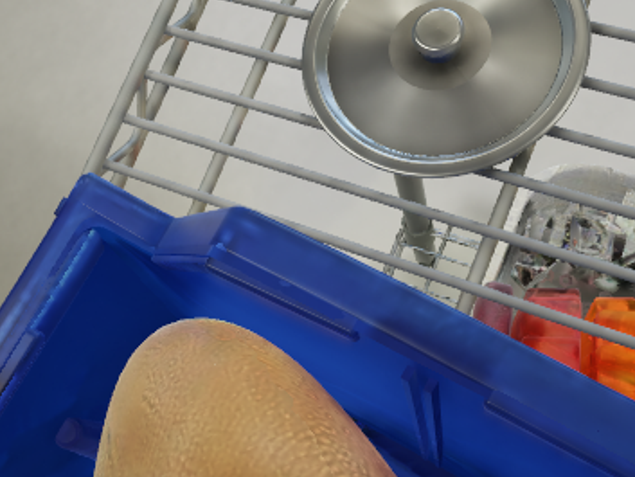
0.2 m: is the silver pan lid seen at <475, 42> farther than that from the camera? yep
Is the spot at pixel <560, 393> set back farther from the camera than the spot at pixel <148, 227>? nope
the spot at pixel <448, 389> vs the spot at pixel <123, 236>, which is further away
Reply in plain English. My answer is the spot at pixel <123, 236>.
